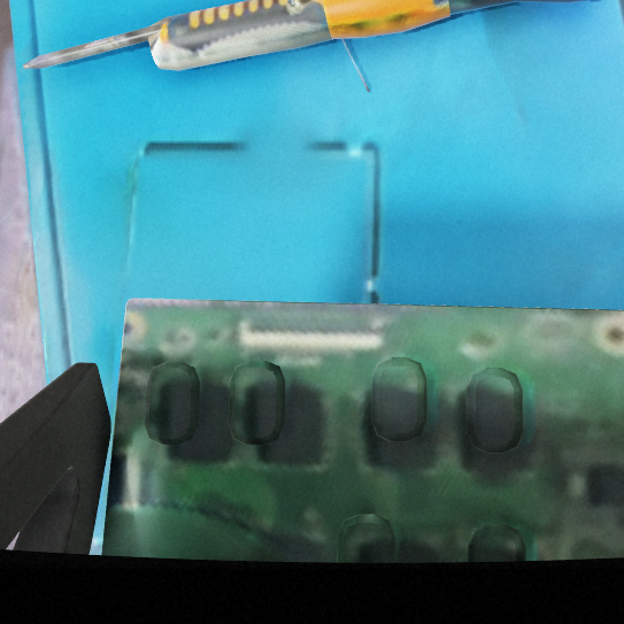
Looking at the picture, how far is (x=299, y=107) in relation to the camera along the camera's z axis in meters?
0.209

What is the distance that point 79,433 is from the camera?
0.129 metres

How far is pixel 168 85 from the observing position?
0.701ft

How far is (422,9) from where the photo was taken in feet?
0.633

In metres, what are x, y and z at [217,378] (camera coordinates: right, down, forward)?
(-0.014, 0.009, 0.137)

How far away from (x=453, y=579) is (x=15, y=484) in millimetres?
100

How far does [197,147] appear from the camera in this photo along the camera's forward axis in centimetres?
21.1

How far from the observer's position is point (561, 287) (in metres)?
0.197

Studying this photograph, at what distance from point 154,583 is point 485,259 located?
0.614ft

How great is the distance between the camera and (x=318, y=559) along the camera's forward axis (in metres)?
0.132

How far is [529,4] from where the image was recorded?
20.3 centimetres

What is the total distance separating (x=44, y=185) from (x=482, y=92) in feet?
0.343

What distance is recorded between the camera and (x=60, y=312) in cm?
21.2

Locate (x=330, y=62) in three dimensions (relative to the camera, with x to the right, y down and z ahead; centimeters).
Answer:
(0.4, -5.9, 20.9)

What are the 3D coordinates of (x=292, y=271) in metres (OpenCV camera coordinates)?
(-0.004, -0.009, 0.206)
